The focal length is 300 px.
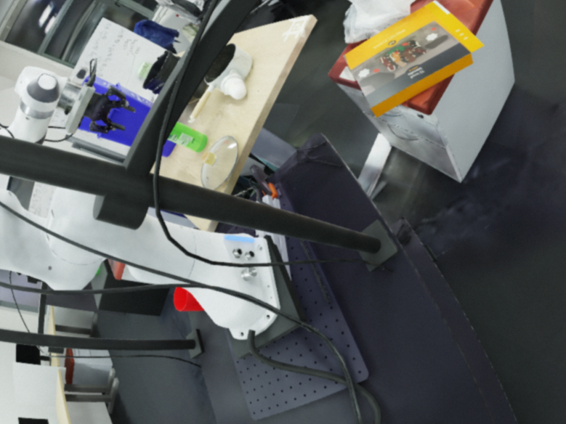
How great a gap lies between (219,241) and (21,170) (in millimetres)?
388

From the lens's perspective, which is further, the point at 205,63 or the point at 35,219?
the point at 35,219

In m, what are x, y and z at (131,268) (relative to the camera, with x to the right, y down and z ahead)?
(-0.235, 0.087, 0.416)

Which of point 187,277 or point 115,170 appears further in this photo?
point 187,277

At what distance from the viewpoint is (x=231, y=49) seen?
92.6cm

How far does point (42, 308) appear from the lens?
64.6 cm

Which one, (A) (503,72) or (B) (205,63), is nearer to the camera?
(B) (205,63)

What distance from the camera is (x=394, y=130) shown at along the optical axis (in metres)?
1.050

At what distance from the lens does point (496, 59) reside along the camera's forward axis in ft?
2.504

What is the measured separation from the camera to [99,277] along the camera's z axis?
2.016m

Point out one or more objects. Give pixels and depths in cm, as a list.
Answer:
- white wavy container (236,86): 83.1 cm
- green bottle (179,137): 87.1 cm
- food box (383,78): 71.1 cm

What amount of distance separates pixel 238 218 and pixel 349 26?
86.5cm

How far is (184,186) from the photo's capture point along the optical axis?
0.250 meters

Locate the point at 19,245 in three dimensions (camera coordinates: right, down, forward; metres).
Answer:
(-0.346, 0.038, 0.282)

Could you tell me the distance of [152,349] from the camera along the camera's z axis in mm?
644

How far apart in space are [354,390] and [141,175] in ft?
1.443

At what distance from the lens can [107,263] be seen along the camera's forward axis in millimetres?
2012

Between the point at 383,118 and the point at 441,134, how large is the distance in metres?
0.280
